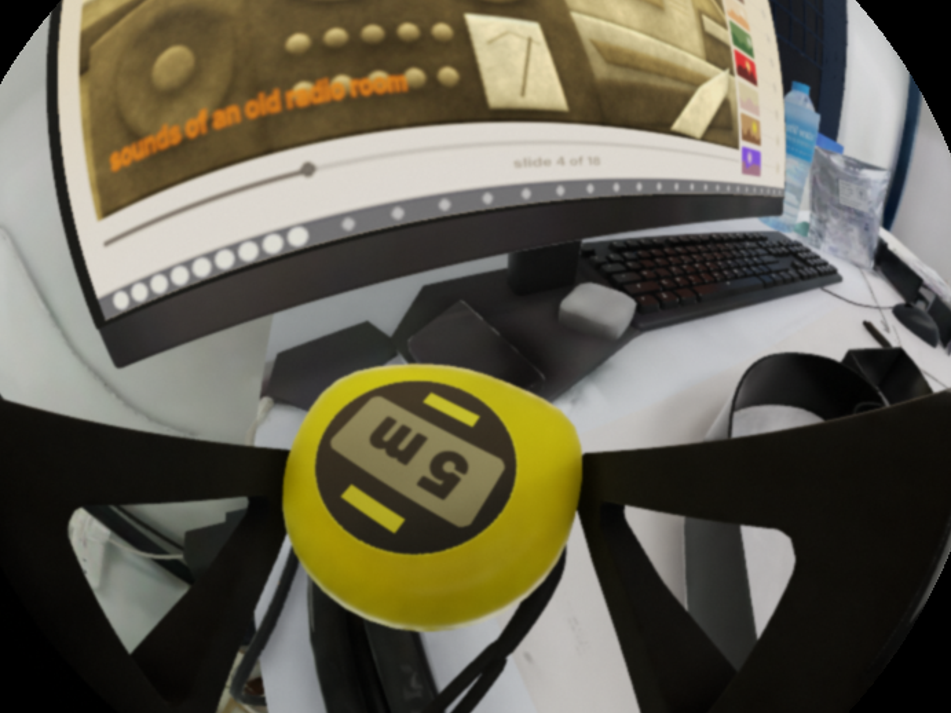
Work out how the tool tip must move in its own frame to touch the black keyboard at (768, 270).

In gripper coordinates, the offset from the fingertips to the black keyboard at (768, 270) is 35.5 cm right, 10.2 cm up and 23.1 cm forward.

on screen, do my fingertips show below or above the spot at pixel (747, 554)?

The fingertips appear above the spot at pixel (747, 554) in the image.

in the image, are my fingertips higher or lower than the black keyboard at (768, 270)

The fingertips are lower in the image.

